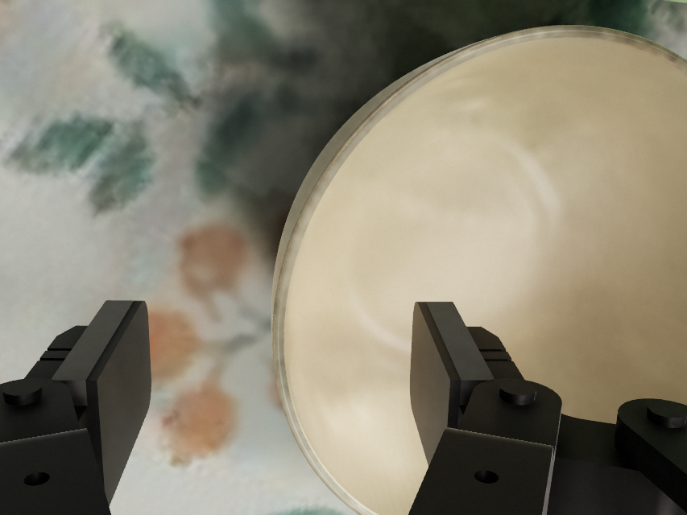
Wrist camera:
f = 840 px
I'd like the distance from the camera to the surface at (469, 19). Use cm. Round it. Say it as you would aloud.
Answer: Twenty-one centimetres.
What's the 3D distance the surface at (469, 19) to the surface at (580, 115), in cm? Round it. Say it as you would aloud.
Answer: Four centimetres.
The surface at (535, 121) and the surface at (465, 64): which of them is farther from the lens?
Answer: The surface at (535, 121).
